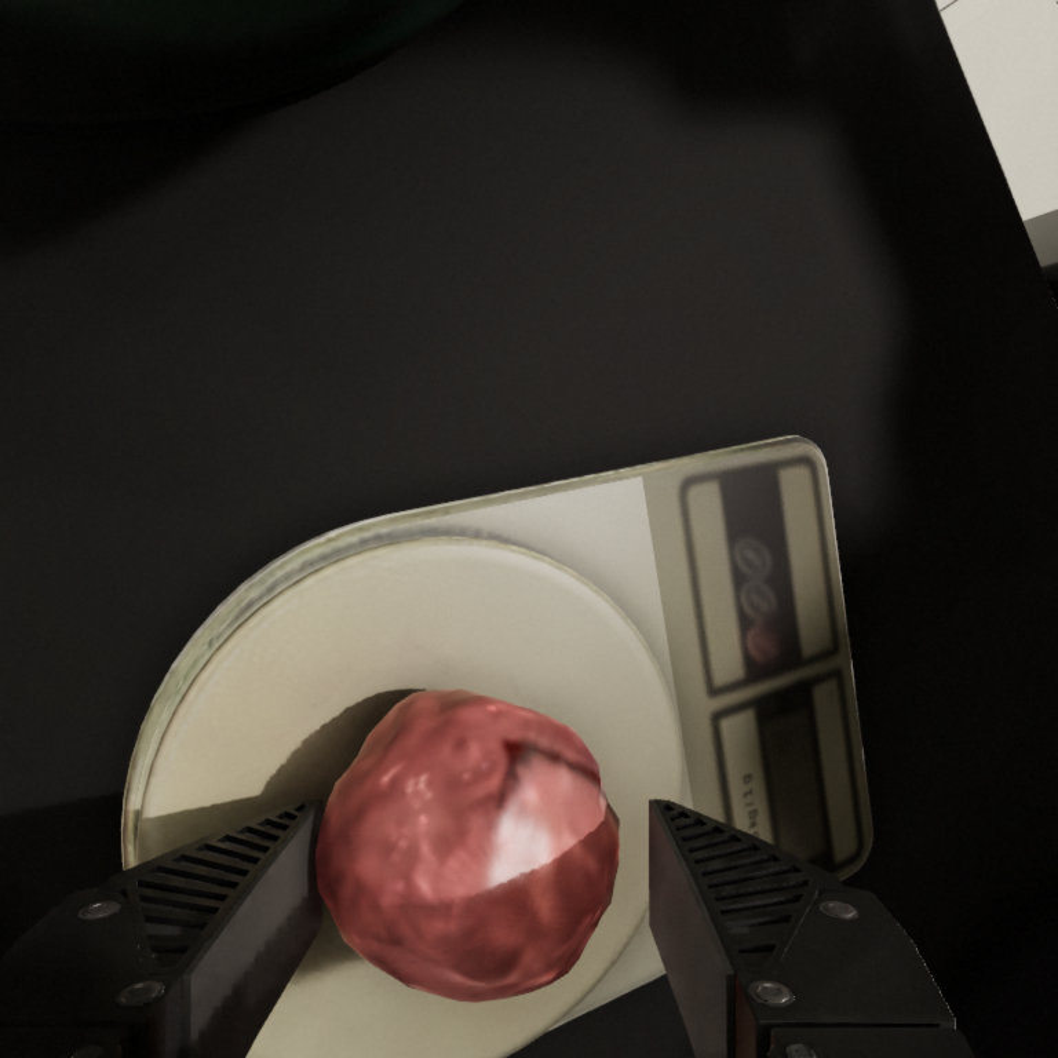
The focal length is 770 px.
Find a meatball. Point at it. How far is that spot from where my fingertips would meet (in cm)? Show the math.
Where the fingertips would meet: pixel (488, 847), depth: about 17.3 cm
Meatball: pixel (445, 791), depth: about 14.9 cm
Forward = object depth - fingertip depth = 14.9 - 17.3 = -2.4 cm
Right of the fingertips: about -0.7 cm
Down from the fingertips: about -2.1 cm
Distance = sqrt(forward^2 + right^2 + down^2) = sqrt((-2.4)^2 + (-0.7)^2 + (-2.1)^2) = 3.3 cm
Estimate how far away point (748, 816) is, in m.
0.243
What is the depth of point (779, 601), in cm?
24.6
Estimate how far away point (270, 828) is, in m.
0.153
